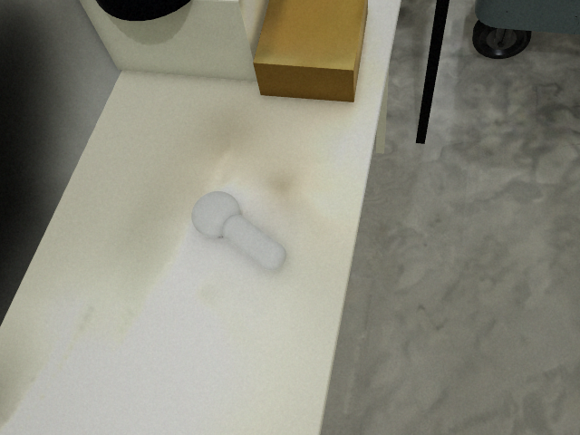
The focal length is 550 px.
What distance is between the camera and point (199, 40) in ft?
2.390

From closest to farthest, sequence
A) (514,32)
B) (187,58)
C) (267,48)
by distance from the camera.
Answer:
(267,48) < (187,58) < (514,32)

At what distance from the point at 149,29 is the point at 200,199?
25.3 centimetres

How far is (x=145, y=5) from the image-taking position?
2.111ft

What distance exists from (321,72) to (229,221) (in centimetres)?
22.9

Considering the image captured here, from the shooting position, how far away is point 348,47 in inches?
27.67

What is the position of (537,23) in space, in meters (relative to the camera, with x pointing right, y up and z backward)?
(0.708, 0.555, -1.553)

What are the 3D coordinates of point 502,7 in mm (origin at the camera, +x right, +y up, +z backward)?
(600, 593, -1537)

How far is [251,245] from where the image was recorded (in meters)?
0.620

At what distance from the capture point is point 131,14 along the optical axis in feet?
2.147

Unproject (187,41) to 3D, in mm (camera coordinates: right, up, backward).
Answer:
(-138, 237, -735)

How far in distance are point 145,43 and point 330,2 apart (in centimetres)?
26.0

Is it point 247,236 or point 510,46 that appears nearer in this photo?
point 247,236

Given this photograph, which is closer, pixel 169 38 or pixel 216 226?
pixel 216 226

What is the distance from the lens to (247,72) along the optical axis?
76.4 cm

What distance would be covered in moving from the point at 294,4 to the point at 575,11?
1109 millimetres

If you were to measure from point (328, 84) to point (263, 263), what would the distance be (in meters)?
0.261

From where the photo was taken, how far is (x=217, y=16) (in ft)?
2.244

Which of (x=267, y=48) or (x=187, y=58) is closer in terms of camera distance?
(x=267, y=48)

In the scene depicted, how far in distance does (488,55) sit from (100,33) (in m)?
1.408

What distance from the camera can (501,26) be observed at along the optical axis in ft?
5.225

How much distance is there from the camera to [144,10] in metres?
0.648

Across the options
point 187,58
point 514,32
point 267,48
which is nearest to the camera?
point 267,48
